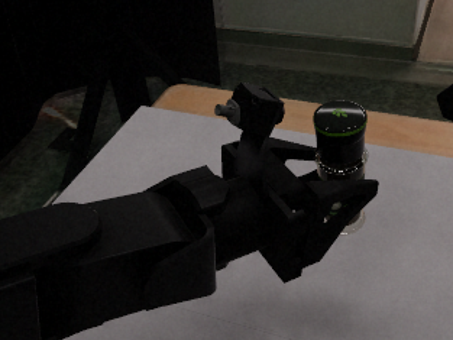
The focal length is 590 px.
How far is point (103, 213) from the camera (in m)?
0.392
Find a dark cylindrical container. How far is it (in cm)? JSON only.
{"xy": [346, 117], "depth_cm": 43.0}
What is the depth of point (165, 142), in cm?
78.0
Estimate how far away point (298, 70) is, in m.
2.047
